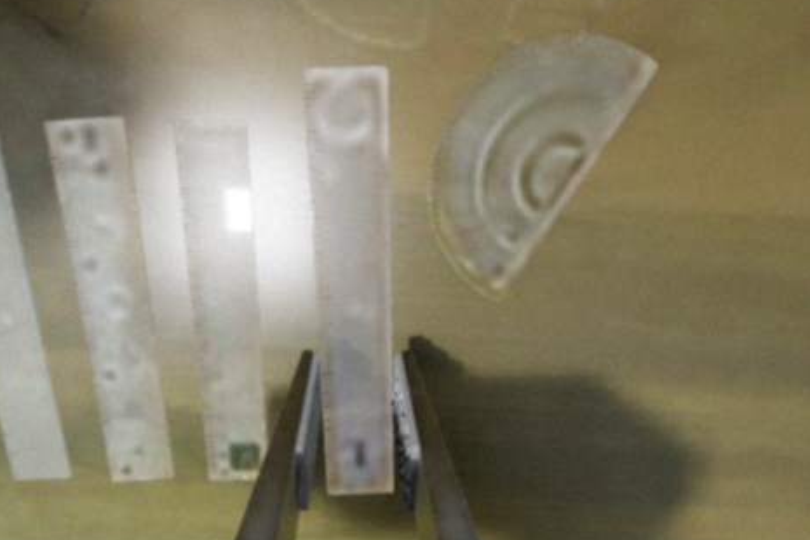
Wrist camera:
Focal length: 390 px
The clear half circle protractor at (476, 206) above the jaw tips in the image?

Yes.

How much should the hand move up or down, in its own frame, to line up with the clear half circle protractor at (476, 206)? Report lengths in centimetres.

Shift 6.0 cm up.

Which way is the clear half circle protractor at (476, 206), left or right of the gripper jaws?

Right, that's it.

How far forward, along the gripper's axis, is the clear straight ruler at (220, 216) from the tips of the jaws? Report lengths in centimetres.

That'd be 3.4 cm.

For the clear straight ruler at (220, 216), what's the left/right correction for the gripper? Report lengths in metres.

Just about 0.055 m left.

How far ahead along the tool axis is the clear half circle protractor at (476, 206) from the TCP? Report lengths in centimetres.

That'd be 3.5 cm.

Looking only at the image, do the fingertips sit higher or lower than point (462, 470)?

In the image, the fingertips appear higher than point (462, 470).

